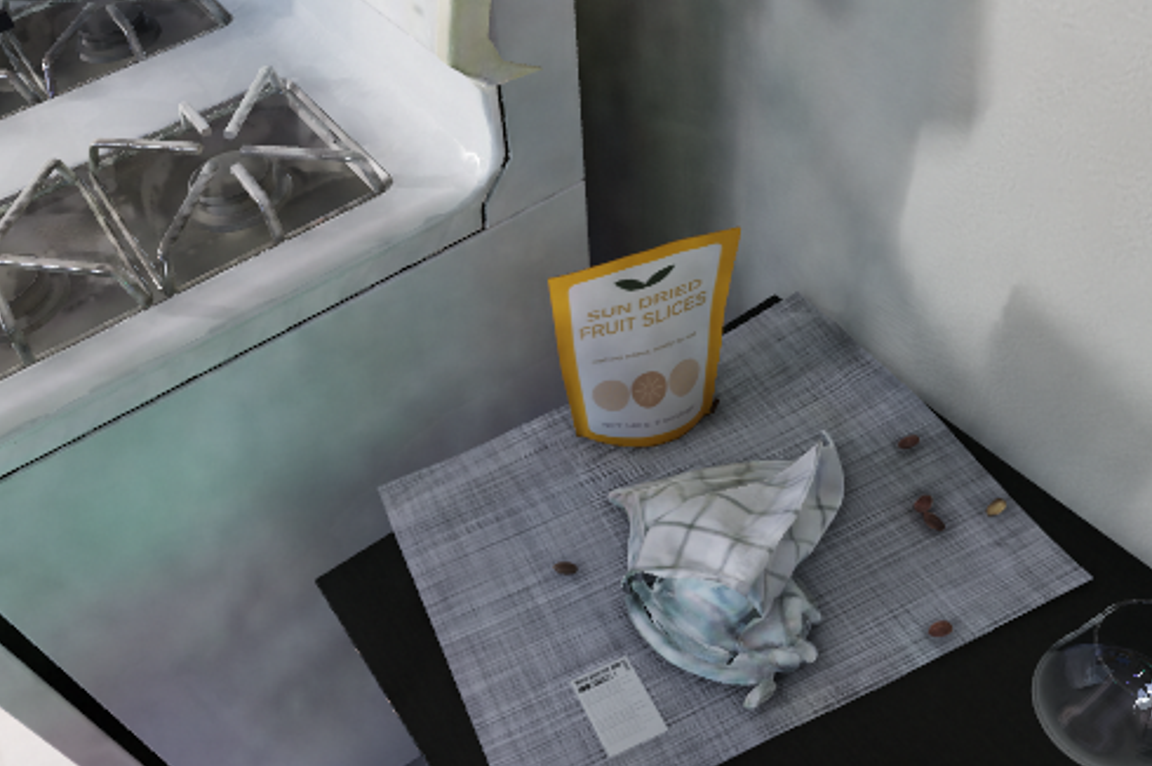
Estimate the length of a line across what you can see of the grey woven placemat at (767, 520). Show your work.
Real size ≈ 44.6 cm
Opposite edges: (451, 672), (952, 432)
Size in the image = √((952 − 451)² + (672 − 432)²) = 556 px
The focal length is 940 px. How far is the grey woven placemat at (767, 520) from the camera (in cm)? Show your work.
Depth = focal length × real size / size in the image = 940 × 44.6 / 556 = 75.4 cm
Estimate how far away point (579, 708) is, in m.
0.668
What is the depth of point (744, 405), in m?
0.817
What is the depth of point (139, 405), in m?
0.724
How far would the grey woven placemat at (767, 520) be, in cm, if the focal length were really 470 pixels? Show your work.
Depth = focal length × real size / size in the image = 470 × 44.6 / 556 = 37.7 cm
